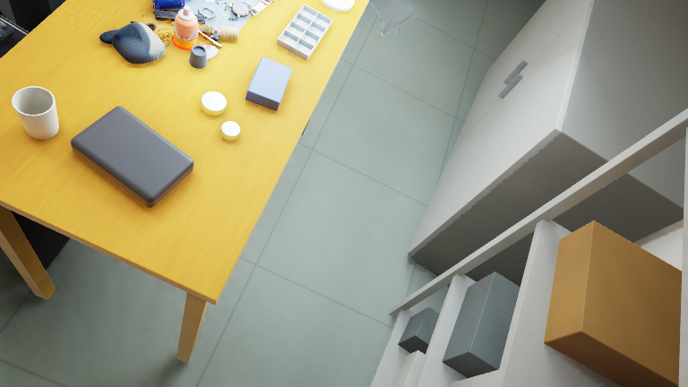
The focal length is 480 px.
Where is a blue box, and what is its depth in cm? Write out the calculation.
Location: (266, 74)
Edge pixels: (252, 77), (284, 89)
Size in pixels = √((284 − 252)² + (89 − 77)²) = 34 px
Real size ≈ 7.9 cm
Depth = focal length × real size / size in pixels = 480 × 7.9 / 34 = 111.5 cm
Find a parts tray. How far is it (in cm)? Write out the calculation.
Location: (317, 23)
Edge pixels: (289, 22), (319, 41)
Size in pixels = √((319 − 289)² + (41 − 22)²) = 36 px
Real size ≈ 9.3 cm
Depth = focal length × real size / size in pixels = 480 × 9.3 / 36 = 124.0 cm
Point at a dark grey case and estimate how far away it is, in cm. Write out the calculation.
Location: (108, 151)
Edge pixels: (91, 124), (174, 187)
Size in pixels = √((174 − 91)² + (187 − 124)²) = 104 px
Real size ≈ 20.1 cm
Depth = focal length × real size / size in pixels = 480 × 20.1 / 104 = 92.8 cm
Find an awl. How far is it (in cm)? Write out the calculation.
Location: (229, 31)
Edge pixels: (206, 32), (238, 32)
Size in pixels = 238 − 206 = 32 px
Real size ≈ 7.9 cm
Depth = focal length × real size / size in pixels = 480 × 7.9 / 32 = 118.5 cm
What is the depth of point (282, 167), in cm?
109.1
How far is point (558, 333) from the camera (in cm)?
100.1
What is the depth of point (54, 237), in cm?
159.3
